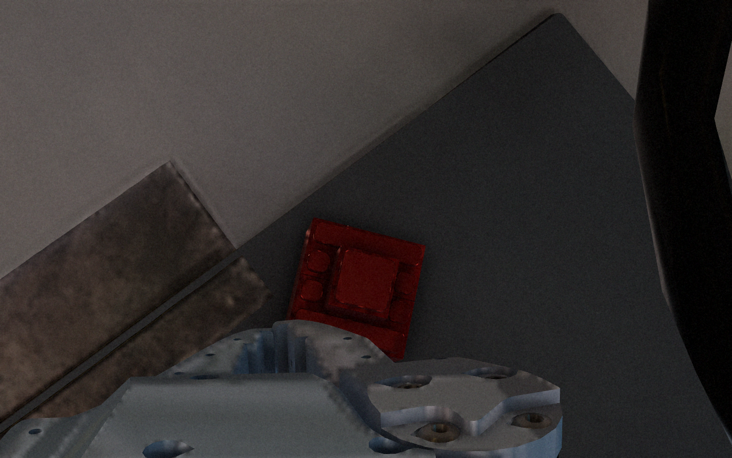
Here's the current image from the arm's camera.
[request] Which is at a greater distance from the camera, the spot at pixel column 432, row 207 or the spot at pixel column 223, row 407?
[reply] The spot at pixel column 432, row 207
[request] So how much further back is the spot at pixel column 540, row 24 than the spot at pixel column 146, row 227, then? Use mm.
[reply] 37 mm
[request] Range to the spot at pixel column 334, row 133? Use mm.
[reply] 261 mm
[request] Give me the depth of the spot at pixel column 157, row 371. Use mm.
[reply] 233 mm
